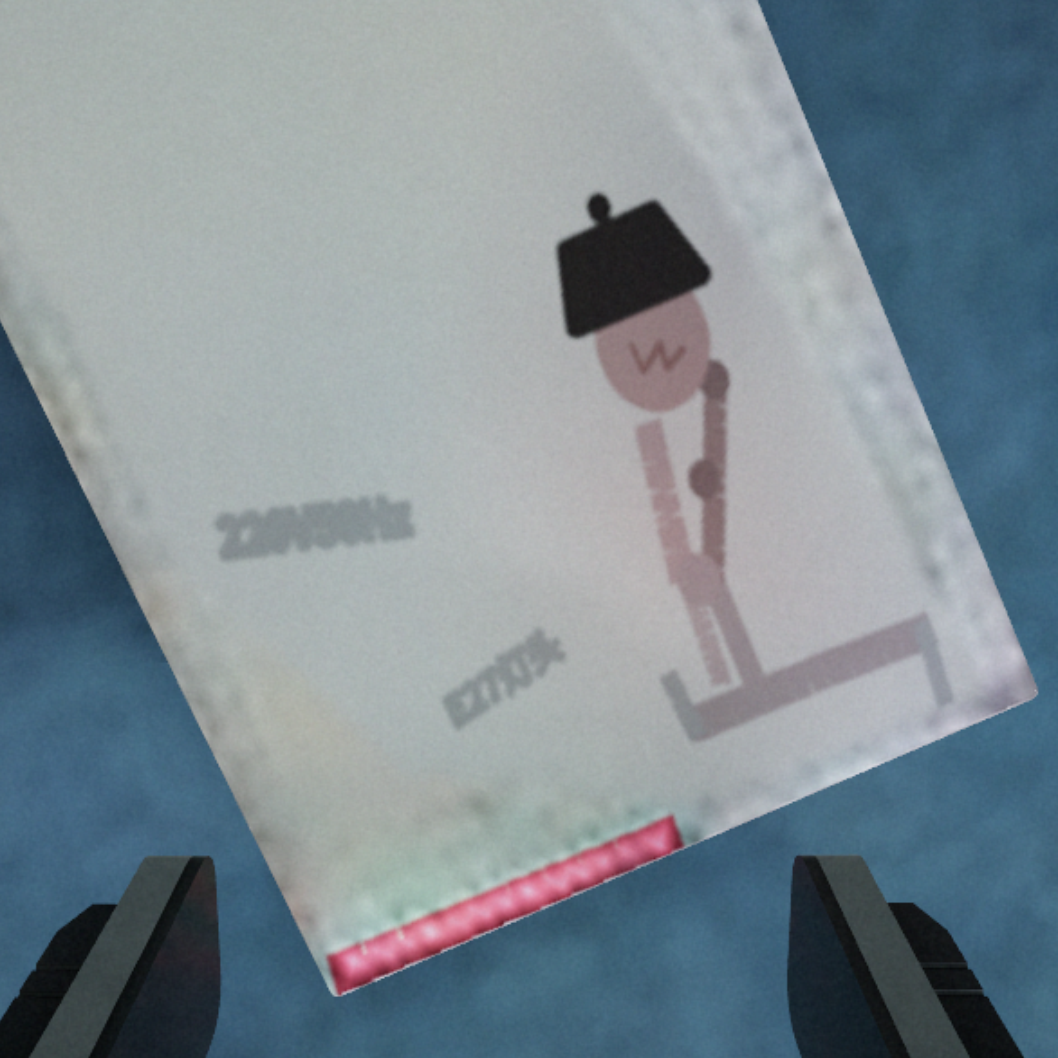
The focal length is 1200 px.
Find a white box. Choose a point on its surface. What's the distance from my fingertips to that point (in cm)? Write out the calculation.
Where the fingertips would meet: at (503, 930), depth ≈ 13.6 cm
White box: at (569, 349), depth ≈ 15.2 cm
Forward = object depth − fingertip depth = 15.2 − 13.6 = 1.6 cm
Right of the fingertips ≈ 0.8 cm
Down from the fingertips ≈ -6.7 cm
Straight-line distance = √(forward² + right² + down²) = √(1.6² + 0.8² + (-6.7)²) = 6.9 cm
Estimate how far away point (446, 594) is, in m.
0.155
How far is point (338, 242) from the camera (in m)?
0.150
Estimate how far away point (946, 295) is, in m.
0.244
